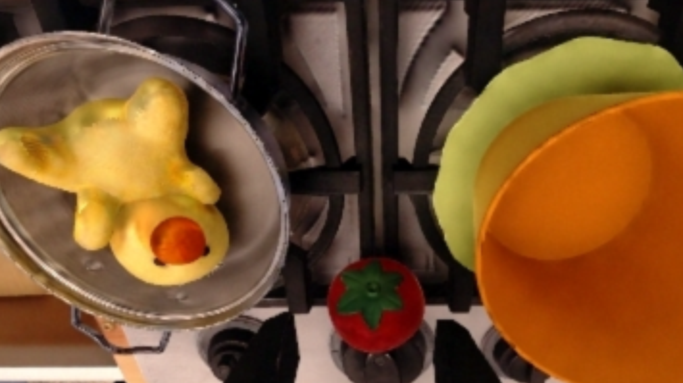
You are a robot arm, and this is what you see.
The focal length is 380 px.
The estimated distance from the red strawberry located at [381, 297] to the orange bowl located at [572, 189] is 8.0cm.
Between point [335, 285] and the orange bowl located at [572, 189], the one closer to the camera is the orange bowl located at [572, 189].
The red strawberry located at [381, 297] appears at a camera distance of 14.1cm.
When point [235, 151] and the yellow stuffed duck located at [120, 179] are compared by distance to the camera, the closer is the yellow stuffed duck located at [120, 179].
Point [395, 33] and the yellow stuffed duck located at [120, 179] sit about 10.0cm from each other.
